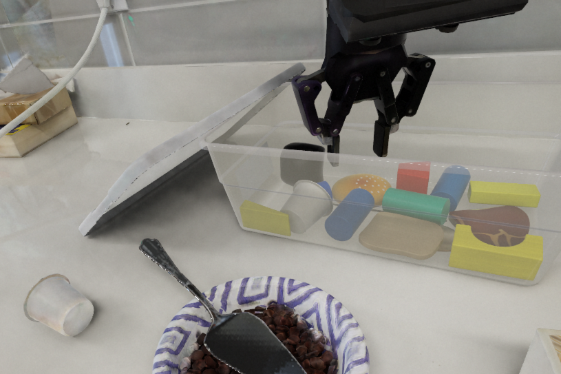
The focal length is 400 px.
Give the 3D distance separating the white coffee pod at (48,299) and the tote lid at (168,152). Roughly is fine. Say it as you would aloud.

seven inches

Find the distance between the cake server at (257,361) and the camera. Roughly is fine. Say it as you would aloud.

eleven inches

how far away is the cake server at (257,361) from the white power cable at (5,129)
Roughly is fine. Say it as you would aloud.

twenty-three inches

Give me the range from the camera to the tote lid at (168,152). Roughly is fine. Say it as you would aloud.

fifteen inches

